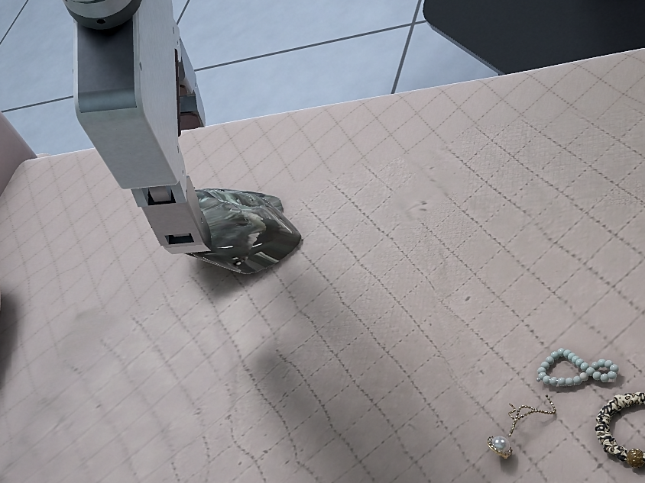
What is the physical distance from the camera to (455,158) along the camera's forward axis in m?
0.951

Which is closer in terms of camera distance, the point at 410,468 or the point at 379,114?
the point at 410,468

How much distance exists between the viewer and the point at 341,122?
1061mm

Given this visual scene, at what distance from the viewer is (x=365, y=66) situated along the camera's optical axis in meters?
1.798

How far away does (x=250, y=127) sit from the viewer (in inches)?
44.35

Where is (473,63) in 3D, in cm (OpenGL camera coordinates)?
(24.7, 29.1, -166.8)

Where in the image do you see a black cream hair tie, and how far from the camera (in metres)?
(623, 401), 0.706 metres

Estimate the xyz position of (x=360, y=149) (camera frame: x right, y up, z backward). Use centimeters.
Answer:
(3.8, 9.2, -101.9)

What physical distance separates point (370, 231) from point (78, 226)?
15.11 inches

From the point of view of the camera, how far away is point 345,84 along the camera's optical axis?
179.1 cm

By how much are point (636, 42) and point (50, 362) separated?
2.380ft

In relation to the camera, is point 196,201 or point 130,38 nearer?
point 130,38

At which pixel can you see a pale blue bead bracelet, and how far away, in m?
(612, 375), 0.723 m

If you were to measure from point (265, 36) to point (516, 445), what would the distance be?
1.422m

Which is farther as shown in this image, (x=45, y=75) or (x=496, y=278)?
(x=45, y=75)

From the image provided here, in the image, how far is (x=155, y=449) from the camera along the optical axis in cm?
87.6

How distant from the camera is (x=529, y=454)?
0.720 m

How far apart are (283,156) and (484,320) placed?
0.336 metres

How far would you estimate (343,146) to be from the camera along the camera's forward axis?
1034mm
